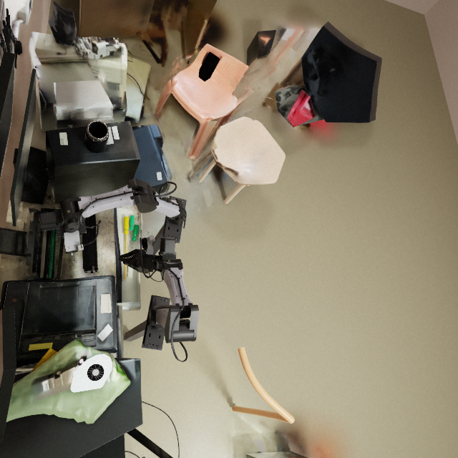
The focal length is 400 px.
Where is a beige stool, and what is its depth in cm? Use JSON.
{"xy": [233, 152], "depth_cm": 240.8}
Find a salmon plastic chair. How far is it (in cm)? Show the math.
Position in the image: (208, 93)
Endpoints: (175, 73), (223, 116)
Size in pixels = sqrt((223 - 175)**2 + (116 - 73)**2) = 64 px
Actual size ~ 39.9 cm
Distance from the camera = focal length * actual size / size in pixels = 400 * 39.9 / 64 = 249.4 cm
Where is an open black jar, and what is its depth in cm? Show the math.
Position in the image: (97, 137)
Endpoints: (95, 153), (98, 120)
Size in pixels = sqrt((98 - 95)**2 + (153 - 120)**2) = 33 px
Actual size ~ 11.4 cm
Distance from the camera = focal length * actual size / size in pixels = 400 * 11.4 / 33 = 138.2 cm
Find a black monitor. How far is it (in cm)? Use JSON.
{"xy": [25, 179], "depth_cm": 156.9}
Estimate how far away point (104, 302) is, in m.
1.362
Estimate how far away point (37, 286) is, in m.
1.316
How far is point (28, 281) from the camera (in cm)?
130.5
